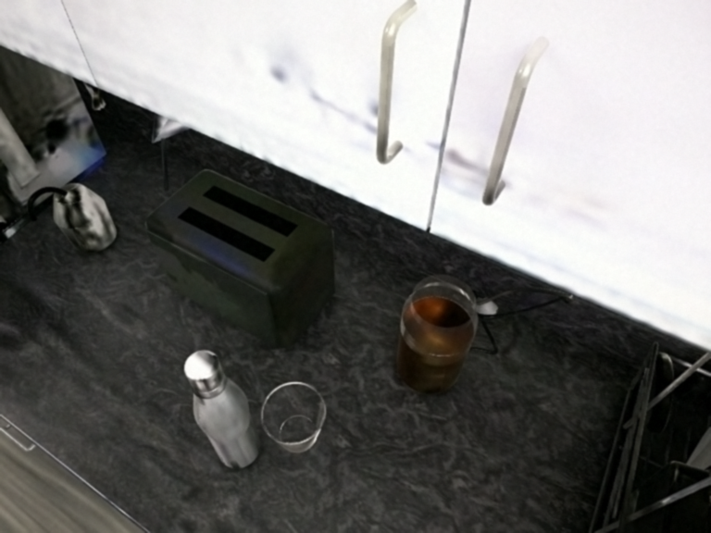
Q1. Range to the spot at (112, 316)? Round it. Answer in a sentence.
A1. The camera sees the spot at (112, 316) at a depth of 0.92m.

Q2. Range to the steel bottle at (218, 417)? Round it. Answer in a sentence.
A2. The camera sees the steel bottle at (218, 417) at a depth of 0.62m.

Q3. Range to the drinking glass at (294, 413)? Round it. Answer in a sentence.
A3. The camera sees the drinking glass at (294, 413) at a depth of 0.81m.

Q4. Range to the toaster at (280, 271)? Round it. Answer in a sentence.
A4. The camera sees the toaster at (280, 271) at a depth of 0.76m.

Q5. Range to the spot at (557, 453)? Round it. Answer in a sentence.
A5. The camera sees the spot at (557, 453) at a depth of 0.78m.

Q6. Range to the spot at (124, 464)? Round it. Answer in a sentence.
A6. The camera sees the spot at (124, 464) at a depth of 0.76m.

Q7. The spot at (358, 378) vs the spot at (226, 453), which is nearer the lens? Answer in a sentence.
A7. For the spot at (358, 378) versus the spot at (226, 453), closer to the camera is the spot at (226, 453).

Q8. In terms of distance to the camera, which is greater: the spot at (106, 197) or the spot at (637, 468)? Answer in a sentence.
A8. Looking at the spot at (106, 197) and the spot at (637, 468), the one further back is the spot at (106, 197).

